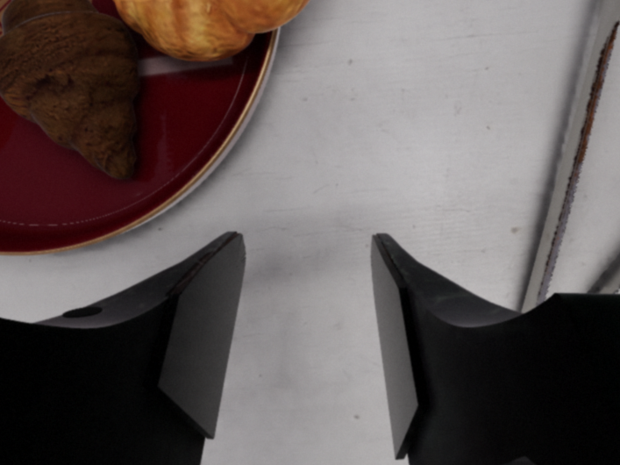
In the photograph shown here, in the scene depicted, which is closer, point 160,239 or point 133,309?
point 133,309

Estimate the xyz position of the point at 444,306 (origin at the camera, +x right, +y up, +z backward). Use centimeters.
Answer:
(2.6, -1.4, -7.7)

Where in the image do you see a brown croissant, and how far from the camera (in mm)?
(34, 57), 195 mm

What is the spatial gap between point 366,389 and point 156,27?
0.231 meters

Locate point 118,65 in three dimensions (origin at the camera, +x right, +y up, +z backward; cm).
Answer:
(-9.8, 8.6, -21.2)

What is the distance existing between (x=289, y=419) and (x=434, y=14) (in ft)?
0.849

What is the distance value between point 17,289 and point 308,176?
0.199 meters

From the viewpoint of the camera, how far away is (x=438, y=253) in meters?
0.243

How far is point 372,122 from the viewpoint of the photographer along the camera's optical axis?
24.2 centimetres

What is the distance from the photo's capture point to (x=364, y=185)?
9.60 inches

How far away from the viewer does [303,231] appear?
24.8cm

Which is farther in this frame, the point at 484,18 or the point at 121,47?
the point at 484,18

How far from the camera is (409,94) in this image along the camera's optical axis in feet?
0.785

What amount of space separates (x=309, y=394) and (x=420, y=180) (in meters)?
0.148

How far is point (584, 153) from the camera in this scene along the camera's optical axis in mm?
212

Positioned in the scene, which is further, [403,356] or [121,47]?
[121,47]

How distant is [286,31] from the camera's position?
0.795 ft

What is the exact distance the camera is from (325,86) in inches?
9.54
